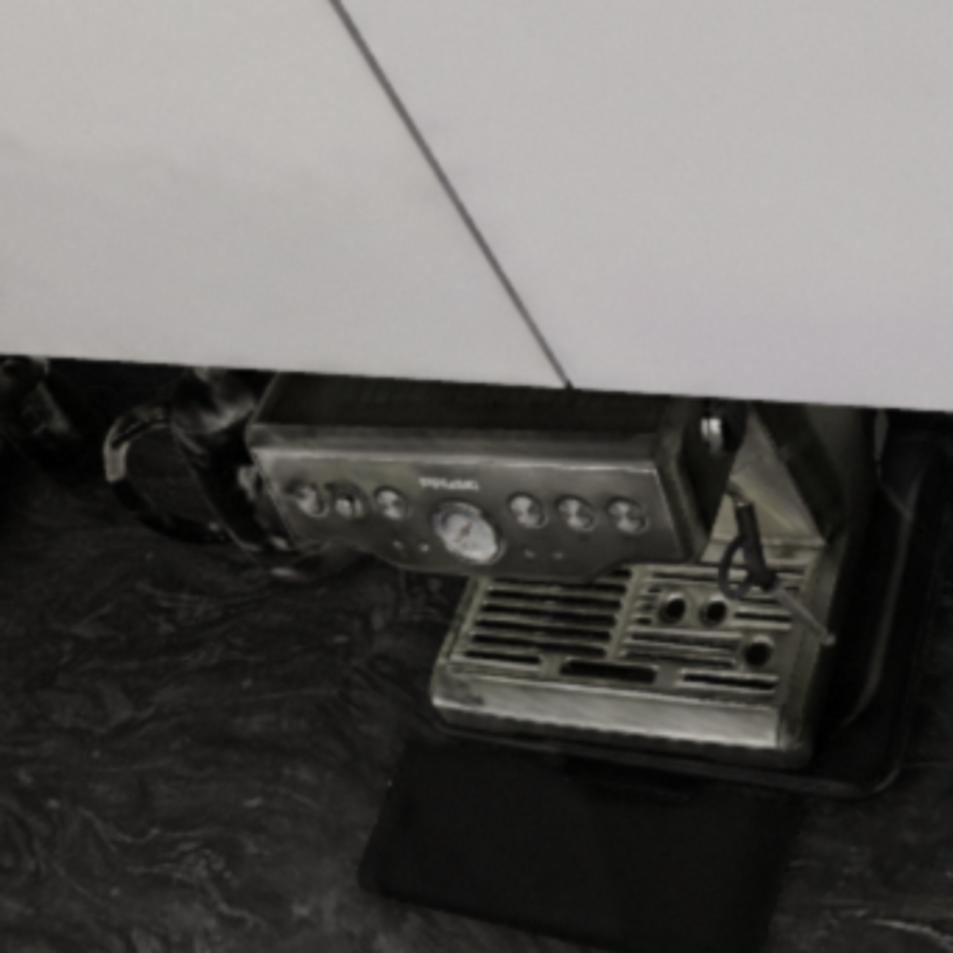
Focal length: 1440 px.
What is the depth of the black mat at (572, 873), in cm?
100.0
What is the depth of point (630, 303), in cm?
60.0
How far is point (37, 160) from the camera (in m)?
0.66
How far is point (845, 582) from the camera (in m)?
1.04
